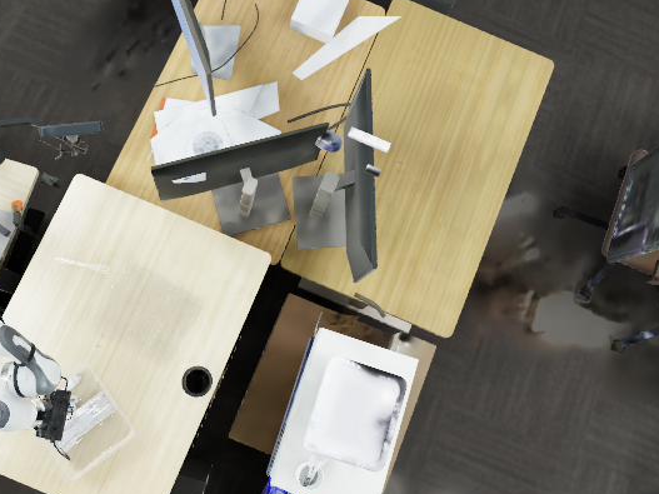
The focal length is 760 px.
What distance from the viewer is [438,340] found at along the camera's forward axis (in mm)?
3360

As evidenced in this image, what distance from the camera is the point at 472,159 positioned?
9.030ft

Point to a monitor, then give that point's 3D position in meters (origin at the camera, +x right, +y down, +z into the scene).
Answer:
[239, 186], at (-0.313, -0.209, 2.624)

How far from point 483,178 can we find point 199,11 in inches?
47.27

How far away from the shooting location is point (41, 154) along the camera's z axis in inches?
130.17

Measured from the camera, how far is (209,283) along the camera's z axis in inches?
94.40

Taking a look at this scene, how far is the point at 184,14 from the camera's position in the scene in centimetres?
219.3

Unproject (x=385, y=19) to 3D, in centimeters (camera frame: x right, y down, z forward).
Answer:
(21.2, -85.4, 280.9)

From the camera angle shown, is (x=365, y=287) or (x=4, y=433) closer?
(x=4, y=433)

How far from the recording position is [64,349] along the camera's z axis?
7.595ft

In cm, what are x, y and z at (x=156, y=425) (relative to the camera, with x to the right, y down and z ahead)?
(-52.0, 53.8, 230.7)

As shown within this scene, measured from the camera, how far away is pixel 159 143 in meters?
2.618

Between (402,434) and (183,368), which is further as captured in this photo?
(402,434)

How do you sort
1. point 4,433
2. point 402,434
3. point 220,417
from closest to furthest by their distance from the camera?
point 4,433 < point 402,434 < point 220,417

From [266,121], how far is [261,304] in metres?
0.929

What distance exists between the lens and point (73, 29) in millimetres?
3420

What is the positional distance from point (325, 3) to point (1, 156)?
124.1 centimetres

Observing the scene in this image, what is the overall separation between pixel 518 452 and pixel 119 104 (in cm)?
232.9

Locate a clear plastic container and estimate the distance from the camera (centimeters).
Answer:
(80, 464), 226.3 centimeters
